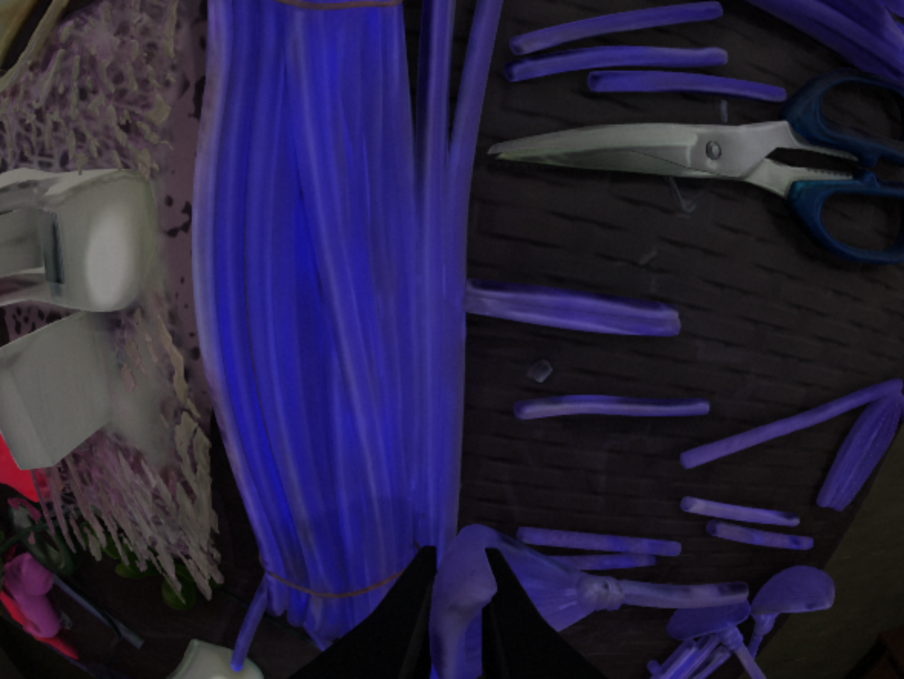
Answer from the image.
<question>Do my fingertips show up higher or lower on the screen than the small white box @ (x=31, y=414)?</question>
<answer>lower</answer>
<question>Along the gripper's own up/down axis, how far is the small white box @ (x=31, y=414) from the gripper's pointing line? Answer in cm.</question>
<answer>up by 2.0 centimetres</answer>
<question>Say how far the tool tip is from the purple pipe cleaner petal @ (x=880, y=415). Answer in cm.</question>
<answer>20.4 centimetres</answer>
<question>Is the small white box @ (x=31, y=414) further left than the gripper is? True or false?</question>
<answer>true</answer>
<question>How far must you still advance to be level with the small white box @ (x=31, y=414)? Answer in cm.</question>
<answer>2.0 centimetres</answer>
